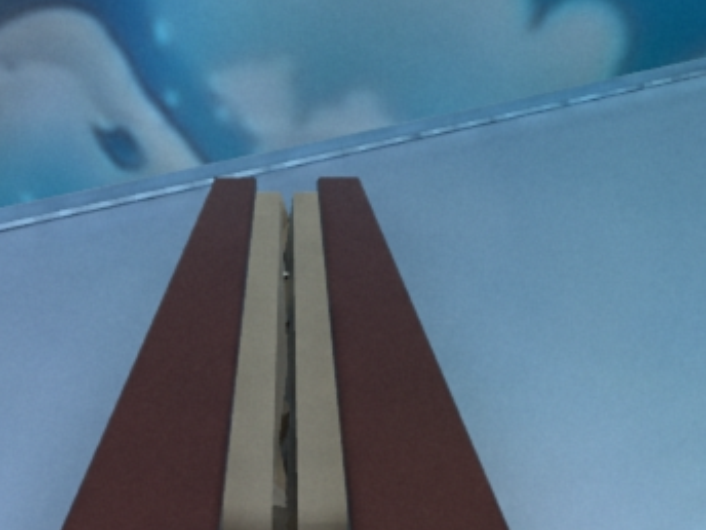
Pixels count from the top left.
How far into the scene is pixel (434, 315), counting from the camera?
89mm
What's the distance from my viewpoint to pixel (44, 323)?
84mm
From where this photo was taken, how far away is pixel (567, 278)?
95mm
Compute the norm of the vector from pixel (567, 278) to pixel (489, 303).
11mm
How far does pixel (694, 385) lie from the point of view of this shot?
81mm
